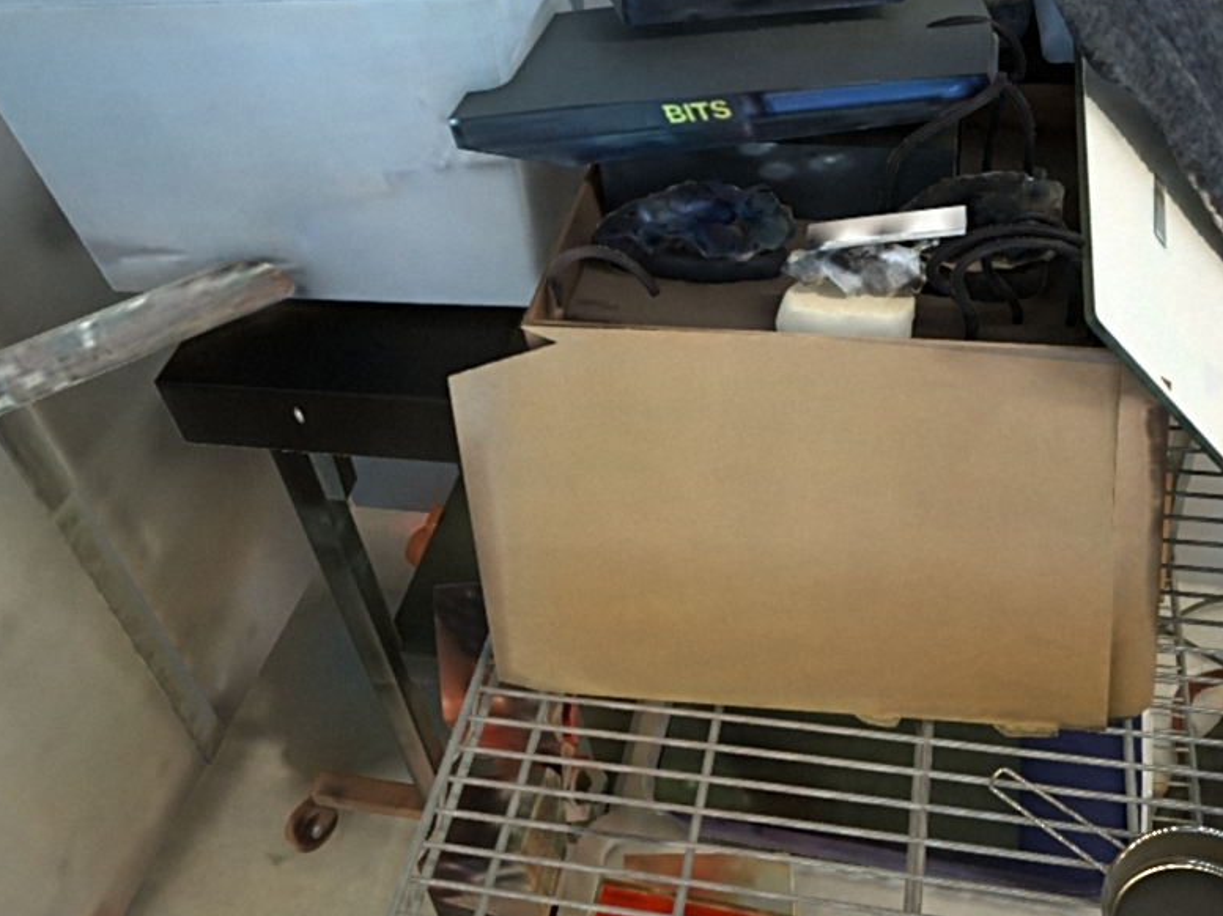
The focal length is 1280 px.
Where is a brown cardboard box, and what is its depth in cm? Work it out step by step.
Location: (716, 554)
Endpoints: (455, 416), (1166, 488)
Apparent size = √((1166 - 455)² + (488 - 416)²) = 715 px
True size ≈ 37.9 cm
Depth = focal length × true size / apparent size = 1280 × 37.9 / 715 = 67.8 cm
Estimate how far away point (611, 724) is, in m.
1.39
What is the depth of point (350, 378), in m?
0.92
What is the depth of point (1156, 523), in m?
0.65
